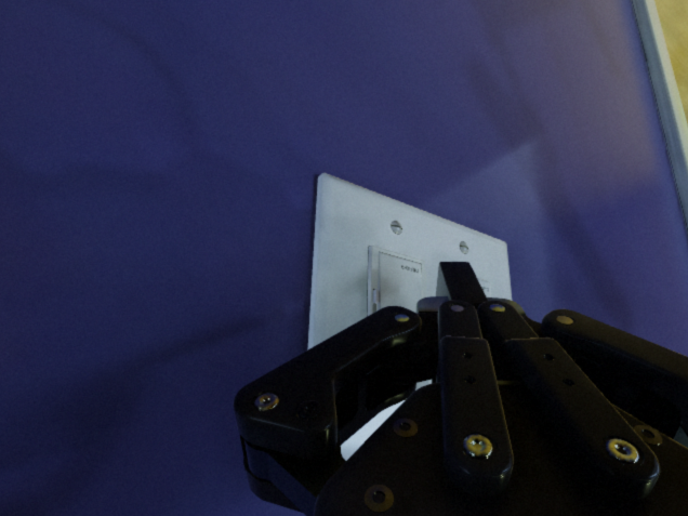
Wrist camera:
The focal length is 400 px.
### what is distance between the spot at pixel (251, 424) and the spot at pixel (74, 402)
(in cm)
about 6.5 centimeters

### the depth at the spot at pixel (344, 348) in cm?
about 10.2 centimeters

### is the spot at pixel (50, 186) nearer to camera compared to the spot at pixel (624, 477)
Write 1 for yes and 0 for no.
0

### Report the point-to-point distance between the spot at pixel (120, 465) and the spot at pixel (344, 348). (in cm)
about 7.4 centimeters

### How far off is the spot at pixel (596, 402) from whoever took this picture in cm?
about 7.6 centimeters

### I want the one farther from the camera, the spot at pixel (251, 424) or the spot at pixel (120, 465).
the spot at pixel (120, 465)

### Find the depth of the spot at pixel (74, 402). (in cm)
about 11.5 centimeters

